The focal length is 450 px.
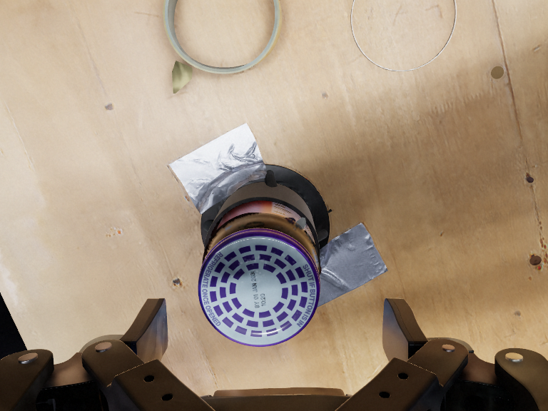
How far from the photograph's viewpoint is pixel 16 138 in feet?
1.187

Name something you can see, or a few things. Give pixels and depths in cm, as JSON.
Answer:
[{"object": "black holder", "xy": [315, 213], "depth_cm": 36.7}, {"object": "beige tape roll", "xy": [168, 18], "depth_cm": 32.0}]

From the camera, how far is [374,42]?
34.5 centimetres

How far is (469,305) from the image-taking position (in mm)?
389

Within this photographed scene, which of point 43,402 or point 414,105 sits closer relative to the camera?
point 43,402

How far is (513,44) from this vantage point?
345mm

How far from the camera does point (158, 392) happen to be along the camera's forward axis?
10.5 cm

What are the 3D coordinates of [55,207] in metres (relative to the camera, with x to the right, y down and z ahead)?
(-0.181, 0.002, 0.373)

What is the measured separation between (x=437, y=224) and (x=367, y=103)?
115 mm

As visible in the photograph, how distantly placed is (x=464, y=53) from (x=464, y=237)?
147mm

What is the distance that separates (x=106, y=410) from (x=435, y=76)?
1.054 ft

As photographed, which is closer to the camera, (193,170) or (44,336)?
(193,170)

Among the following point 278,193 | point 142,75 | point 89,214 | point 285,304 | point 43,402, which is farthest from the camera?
point 89,214

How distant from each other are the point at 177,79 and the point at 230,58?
0.045 meters

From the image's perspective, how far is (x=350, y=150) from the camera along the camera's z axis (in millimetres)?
362

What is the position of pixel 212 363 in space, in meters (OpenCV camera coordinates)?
(-0.054, 0.140, 0.402)

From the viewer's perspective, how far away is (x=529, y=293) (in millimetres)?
386

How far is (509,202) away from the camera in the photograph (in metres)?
0.370
